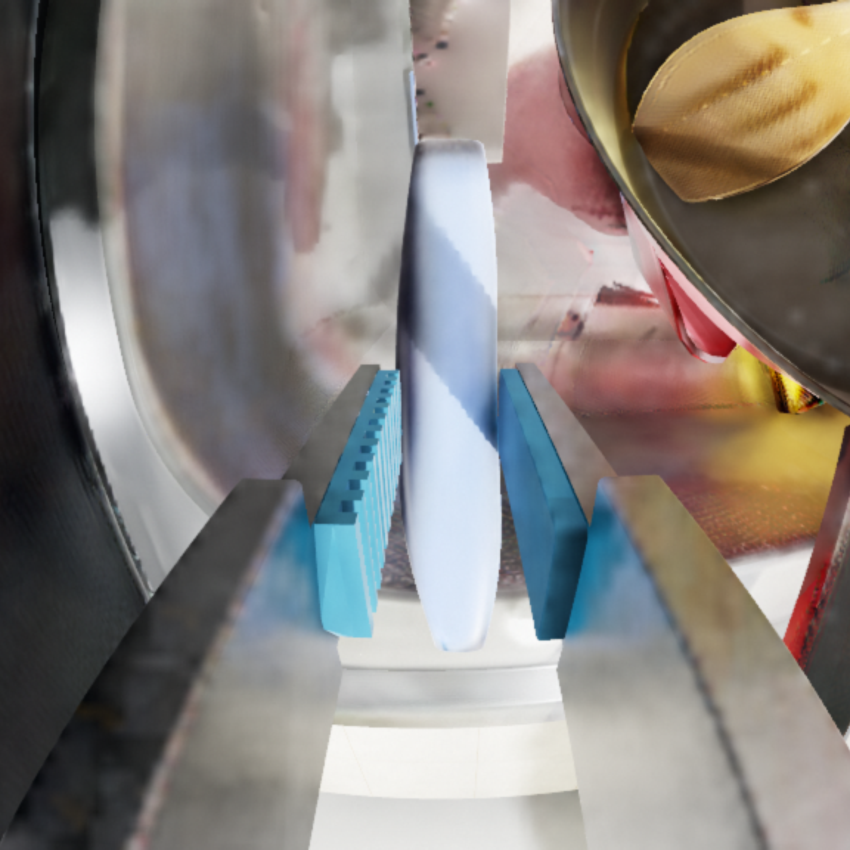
Euclidean distance, fingertips → the wooden spoon at pixel 738,115?
(A) 13.6 centimetres (B) 6.2 centimetres (C) 2.9 centimetres
(A) 13.6 centimetres
